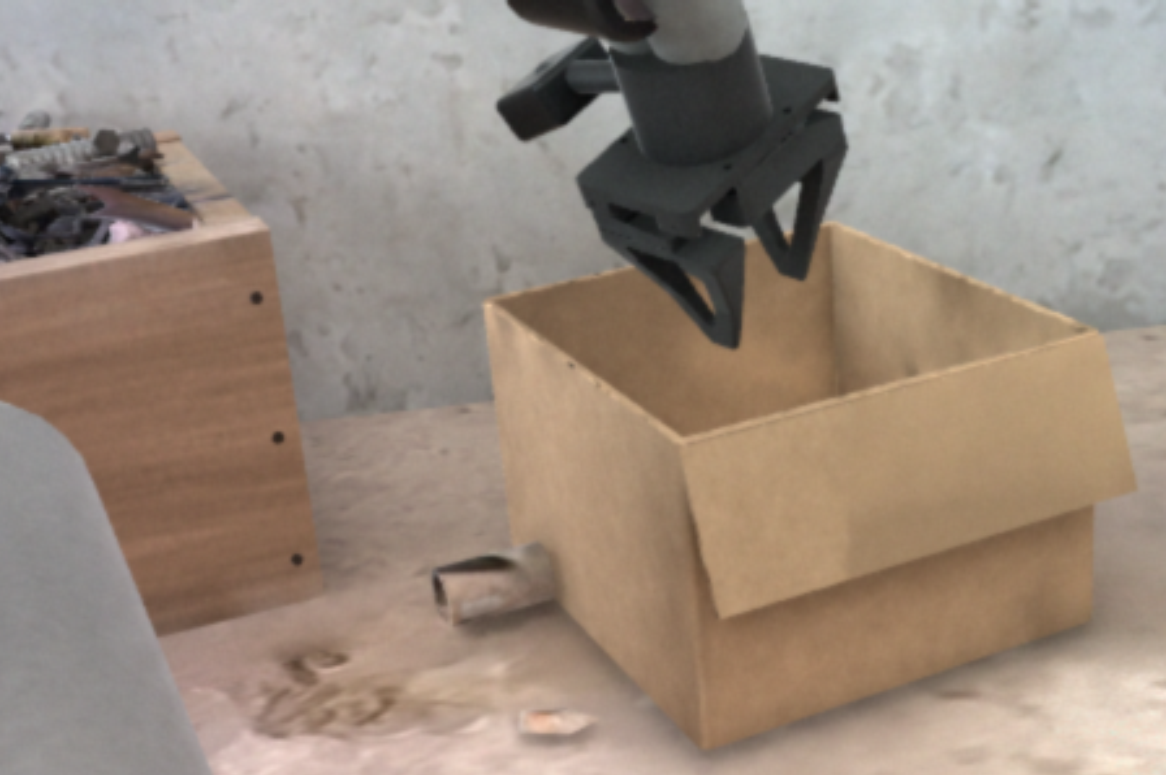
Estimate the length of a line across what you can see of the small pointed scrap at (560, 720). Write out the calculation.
Actual span ≈ 3.3 cm
Opposite edges: (521, 720), (598, 720)
Span in pixels = 598 - 521 = 77 px
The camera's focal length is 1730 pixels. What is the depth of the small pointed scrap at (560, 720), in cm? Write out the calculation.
Depth = focal length × actual span / span in pixels = 1730 × 3.3 / 77 = 74.1 cm
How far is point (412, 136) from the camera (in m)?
1.01
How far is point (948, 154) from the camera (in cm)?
104.7
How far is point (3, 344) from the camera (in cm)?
75.4
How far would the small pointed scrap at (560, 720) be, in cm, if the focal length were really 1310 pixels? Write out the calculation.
Depth = focal length × actual span / span in pixels = 1310 × 3.3 / 77 = 56.1 cm
